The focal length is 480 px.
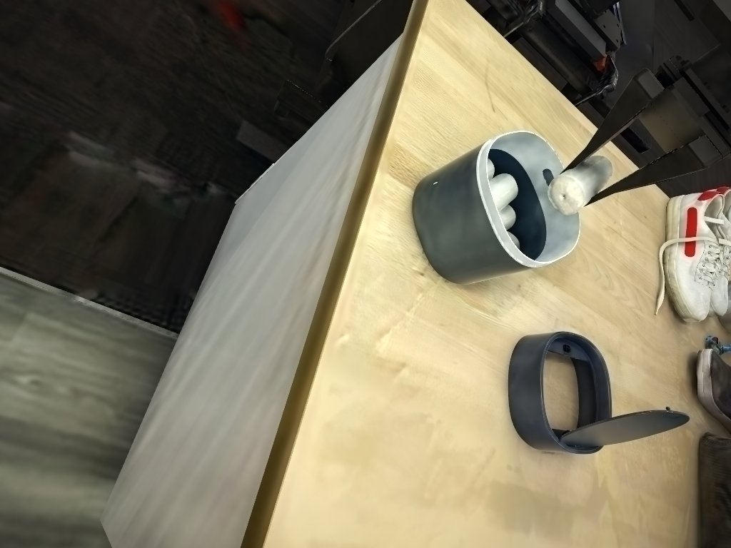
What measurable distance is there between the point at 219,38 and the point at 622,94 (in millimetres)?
1343

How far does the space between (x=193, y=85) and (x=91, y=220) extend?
0.482 meters

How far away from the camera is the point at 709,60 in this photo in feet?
1.116

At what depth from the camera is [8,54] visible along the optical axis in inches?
42.83

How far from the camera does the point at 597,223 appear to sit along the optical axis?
715mm

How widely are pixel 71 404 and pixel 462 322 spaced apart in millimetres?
918

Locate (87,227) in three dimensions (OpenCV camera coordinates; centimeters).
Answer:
(-64.5, -10.8, 110.5)

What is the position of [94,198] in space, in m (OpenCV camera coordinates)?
(-0.641, -0.180, 1.126)

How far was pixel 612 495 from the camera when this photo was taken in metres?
0.596

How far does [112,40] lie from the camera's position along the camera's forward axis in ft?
4.026

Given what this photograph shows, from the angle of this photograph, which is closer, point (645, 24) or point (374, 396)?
point (374, 396)

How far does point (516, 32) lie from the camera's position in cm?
100.8

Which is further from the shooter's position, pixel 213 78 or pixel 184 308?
pixel 213 78

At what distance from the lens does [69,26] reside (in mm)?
1176

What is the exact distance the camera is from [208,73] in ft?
4.460

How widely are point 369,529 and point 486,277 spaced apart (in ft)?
0.845
